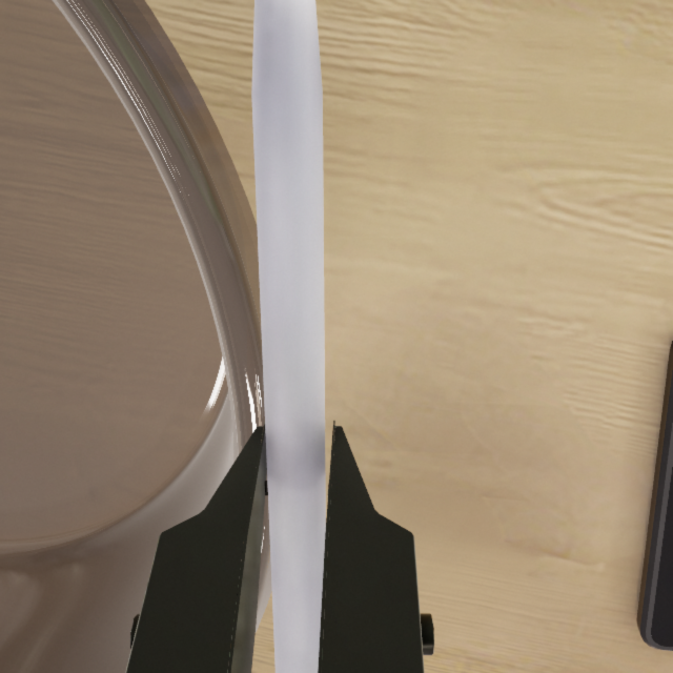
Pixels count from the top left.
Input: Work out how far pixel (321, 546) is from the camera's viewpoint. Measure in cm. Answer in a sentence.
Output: I'd say 14.6 centimeters.
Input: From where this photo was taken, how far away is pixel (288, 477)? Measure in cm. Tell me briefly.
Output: Estimated at 13.7 centimeters.
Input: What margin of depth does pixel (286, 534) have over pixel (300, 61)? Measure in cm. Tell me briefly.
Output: Close to 3.1 centimeters.
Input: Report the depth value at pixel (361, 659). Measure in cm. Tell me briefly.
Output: Roughly 9.2 centimeters from the viewpoint.
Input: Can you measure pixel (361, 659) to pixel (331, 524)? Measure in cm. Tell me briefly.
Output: Looks like 2.3 centimeters.
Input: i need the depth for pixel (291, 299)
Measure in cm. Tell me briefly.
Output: Estimated at 12.4 centimeters.
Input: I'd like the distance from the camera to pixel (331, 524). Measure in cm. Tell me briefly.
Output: Estimated at 11.1 centimeters.
